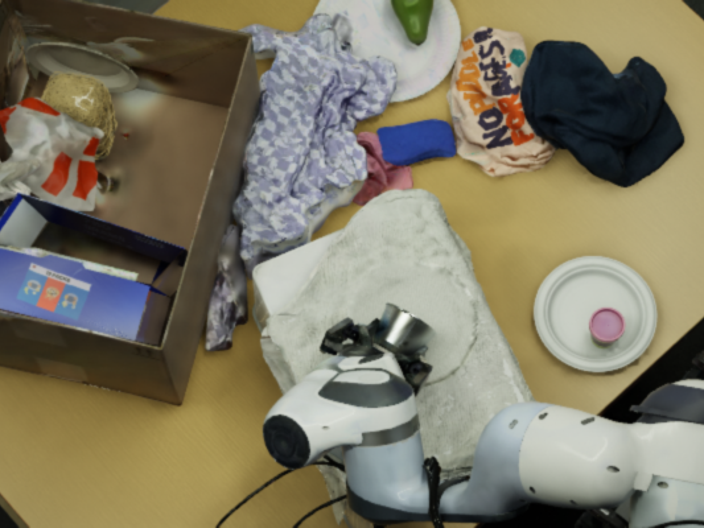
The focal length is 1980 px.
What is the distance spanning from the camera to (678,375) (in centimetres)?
357.3

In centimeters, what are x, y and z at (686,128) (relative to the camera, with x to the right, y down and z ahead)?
(49.6, -20.1, 294.1)

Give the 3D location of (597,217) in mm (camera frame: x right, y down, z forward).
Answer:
(359, -69, 2893)

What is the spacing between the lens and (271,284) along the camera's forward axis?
2693 millimetres

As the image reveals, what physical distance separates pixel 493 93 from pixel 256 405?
0.576 meters

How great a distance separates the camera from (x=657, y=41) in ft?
9.817

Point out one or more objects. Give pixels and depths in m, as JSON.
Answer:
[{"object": "white plate", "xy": [558, 295], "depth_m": 2.848}, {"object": "dark navy cloth", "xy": [560, 75], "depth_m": 2.894}, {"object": "peach printed cloth", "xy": [485, 106], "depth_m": 2.918}, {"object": "purple patterned cloth", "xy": [281, 207], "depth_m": 2.801}]

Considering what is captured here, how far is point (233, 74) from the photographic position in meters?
2.839

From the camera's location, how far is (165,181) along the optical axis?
2.915 m

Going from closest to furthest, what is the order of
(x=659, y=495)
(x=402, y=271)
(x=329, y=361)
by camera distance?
(x=659, y=495) → (x=329, y=361) → (x=402, y=271)

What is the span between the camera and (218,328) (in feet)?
9.238

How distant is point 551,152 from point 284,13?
0.464m

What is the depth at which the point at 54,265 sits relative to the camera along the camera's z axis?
2.598m

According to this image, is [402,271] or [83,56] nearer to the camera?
[402,271]

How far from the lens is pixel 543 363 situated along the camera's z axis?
9.238ft

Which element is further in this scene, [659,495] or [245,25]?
[245,25]

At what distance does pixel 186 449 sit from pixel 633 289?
0.676 m

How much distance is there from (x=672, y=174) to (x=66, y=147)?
2.905ft
